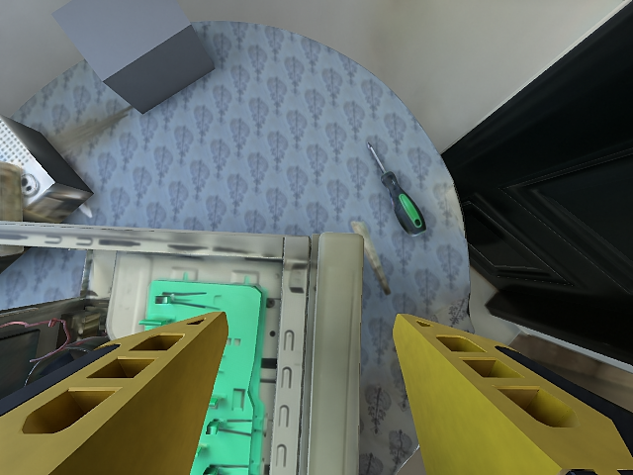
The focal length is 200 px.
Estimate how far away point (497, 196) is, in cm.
54.4
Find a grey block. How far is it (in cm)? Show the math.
Location: (149, 54)
Edges: (91, 67), (182, 9)
Apparent span = √((182 − 91)² + (67 − 9)²) = 108 px
Physical span ≈ 15.1 cm
Distance = focal length × physical span ÷ apparent span = 200 × 15.1 ÷ 108 = 28.0 cm
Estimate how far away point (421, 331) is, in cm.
7.3
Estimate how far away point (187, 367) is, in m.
0.061
